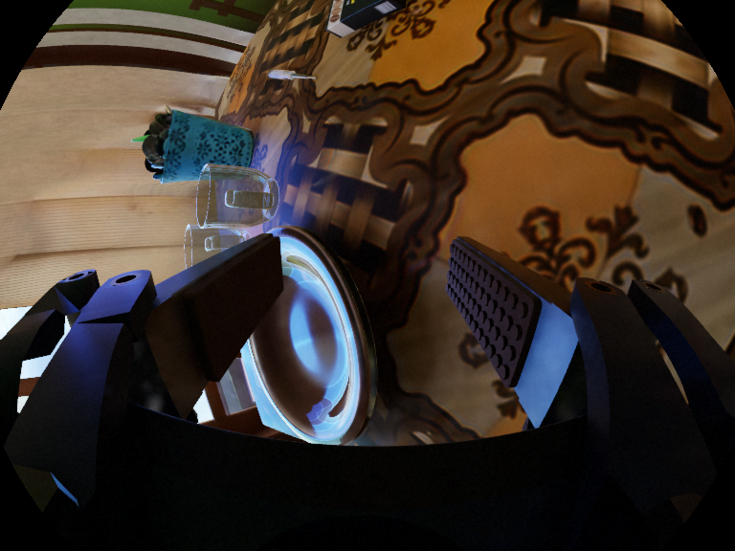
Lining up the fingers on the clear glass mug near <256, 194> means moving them 11.1 centimetres to the left and 2.1 centimetres up.
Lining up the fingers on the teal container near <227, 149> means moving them 20.3 centimetres to the left and 9.0 centimetres up.
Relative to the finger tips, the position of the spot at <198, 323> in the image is lower.
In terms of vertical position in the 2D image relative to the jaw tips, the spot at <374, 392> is further down.
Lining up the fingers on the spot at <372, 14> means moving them 0.5 centimetres to the right and 20.3 centimetres up.
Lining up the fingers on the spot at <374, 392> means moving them 0.6 centimetres to the right and 10.9 centimetres down.
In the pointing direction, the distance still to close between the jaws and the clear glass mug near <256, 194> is 17.2 centimetres.
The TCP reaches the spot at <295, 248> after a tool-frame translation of 6.0 centimetres to the left, 2.4 centimetres down and 12.4 centimetres forward.
